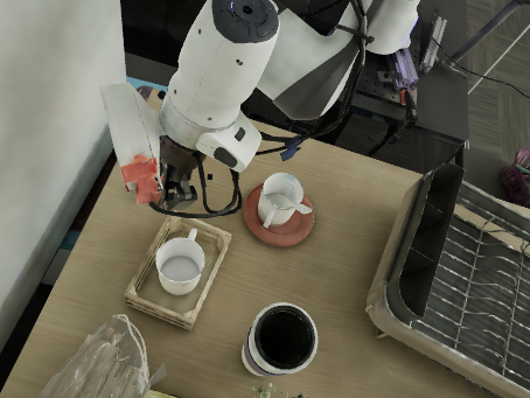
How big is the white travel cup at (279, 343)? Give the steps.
Actual size: about 9.1 cm
Endpoints: (279, 302), (279, 375)
Apparent size = 375 - 302 = 73 px
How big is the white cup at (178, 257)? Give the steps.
Actual size: about 9.0 cm
Endpoints: (173, 239), (189, 291)
Apparent size = sqrt((189 - 173)^2 + (291 - 239)^2) = 54 px
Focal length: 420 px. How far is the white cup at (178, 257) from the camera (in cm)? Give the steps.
Depth = focal length * actual size / apparent size = 420 * 9.0 / 54 = 70.0 cm
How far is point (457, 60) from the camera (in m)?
1.14
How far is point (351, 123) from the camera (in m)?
1.99
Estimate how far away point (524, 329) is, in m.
0.78
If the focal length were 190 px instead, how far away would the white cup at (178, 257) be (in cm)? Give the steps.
Depth = focal length * actual size / apparent size = 190 * 9.0 / 54 = 31.7 cm
